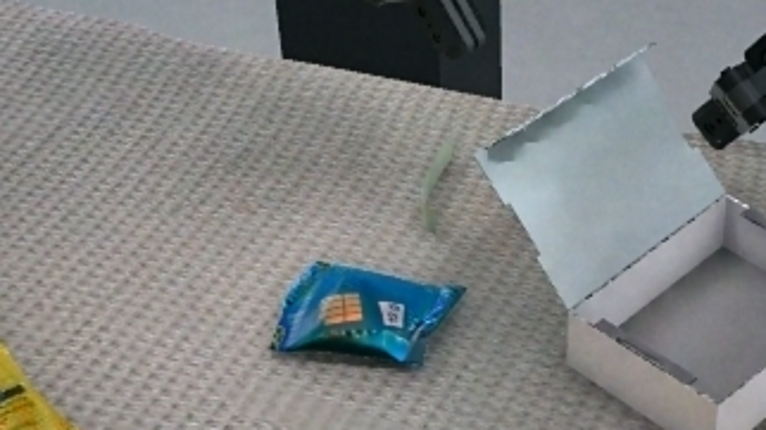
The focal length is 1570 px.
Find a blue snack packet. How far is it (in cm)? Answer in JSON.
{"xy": [331, 293], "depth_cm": 83.4}
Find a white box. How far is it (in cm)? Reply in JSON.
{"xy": [741, 274], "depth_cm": 86.8}
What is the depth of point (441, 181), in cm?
93.9
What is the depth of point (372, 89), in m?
1.016
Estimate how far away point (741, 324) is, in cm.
83.7
